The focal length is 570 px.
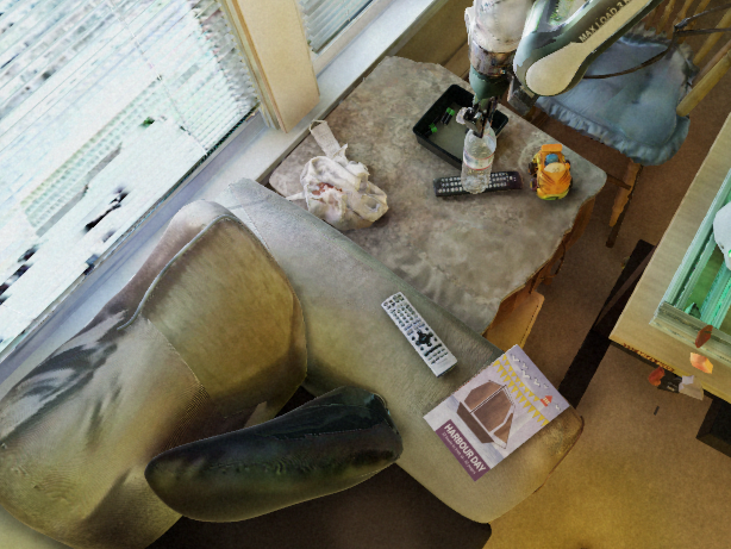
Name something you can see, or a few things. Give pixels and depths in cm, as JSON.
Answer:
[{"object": "big window blind", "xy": [99, 173], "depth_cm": 126.6}, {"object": "harbour day booklet", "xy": [510, 401], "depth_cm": 102.9}, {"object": "crumpled white cloth", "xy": [323, 181], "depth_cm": 136.4}]

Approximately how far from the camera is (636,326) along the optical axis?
1.052 metres

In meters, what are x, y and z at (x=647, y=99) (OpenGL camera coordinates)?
(0.782, 0.463, -1.583)

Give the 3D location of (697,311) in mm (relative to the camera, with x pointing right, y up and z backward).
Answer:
(627, -74, -1012)

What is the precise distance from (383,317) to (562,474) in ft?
2.981

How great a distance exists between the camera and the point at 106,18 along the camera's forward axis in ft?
3.597

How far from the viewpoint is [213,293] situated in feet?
3.476

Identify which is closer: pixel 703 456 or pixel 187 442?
pixel 187 442

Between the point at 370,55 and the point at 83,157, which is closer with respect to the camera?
the point at 83,157

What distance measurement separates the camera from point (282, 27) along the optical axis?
1352 millimetres

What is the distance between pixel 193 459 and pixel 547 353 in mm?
1192

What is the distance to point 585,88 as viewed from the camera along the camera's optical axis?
1.617 metres

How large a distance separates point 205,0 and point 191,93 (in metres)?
0.181

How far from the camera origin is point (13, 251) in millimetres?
1212

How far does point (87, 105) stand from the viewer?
45.64 inches

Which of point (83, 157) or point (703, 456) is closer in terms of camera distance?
point (83, 157)

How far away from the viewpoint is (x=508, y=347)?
154.4 centimetres

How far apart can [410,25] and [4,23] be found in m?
1.014
